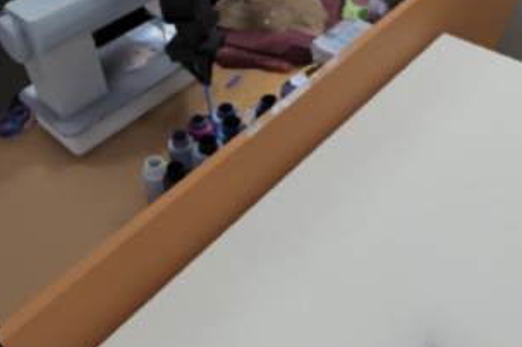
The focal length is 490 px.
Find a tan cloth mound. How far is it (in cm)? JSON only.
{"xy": [301, 6], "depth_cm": 116.7}
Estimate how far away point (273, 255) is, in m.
0.713
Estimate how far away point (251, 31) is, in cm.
116.5
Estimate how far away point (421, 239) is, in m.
0.720
